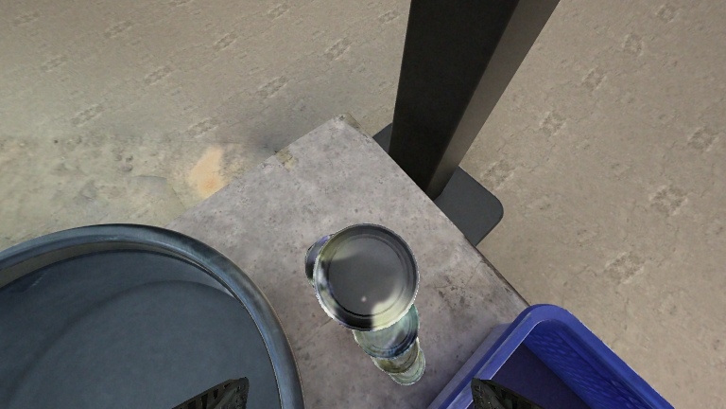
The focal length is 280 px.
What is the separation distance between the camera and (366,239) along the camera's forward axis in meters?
0.145

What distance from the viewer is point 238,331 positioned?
438 millimetres

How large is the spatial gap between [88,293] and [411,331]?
0.505 m

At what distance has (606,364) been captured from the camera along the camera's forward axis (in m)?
0.331

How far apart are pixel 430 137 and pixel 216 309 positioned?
1.635 feet

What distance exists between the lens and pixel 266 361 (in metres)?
0.423

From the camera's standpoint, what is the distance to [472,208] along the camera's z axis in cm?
101.0

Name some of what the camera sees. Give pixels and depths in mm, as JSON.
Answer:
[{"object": "small can", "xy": [351, 261], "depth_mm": 140}]

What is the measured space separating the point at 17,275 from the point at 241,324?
276mm

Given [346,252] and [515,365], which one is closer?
[346,252]

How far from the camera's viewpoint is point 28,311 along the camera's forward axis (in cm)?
38.6

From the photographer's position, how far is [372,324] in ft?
0.425

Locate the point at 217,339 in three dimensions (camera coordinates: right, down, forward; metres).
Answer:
(-0.225, 0.208, 0.433)

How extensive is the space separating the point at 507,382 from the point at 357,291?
42.2 cm

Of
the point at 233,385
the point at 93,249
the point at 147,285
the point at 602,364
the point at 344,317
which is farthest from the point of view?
the point at 147,285

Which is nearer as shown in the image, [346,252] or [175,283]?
[346,252]

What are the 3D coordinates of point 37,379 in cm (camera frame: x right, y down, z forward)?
(-47.8, 25.6, 41.1)

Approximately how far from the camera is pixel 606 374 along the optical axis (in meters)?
0.340
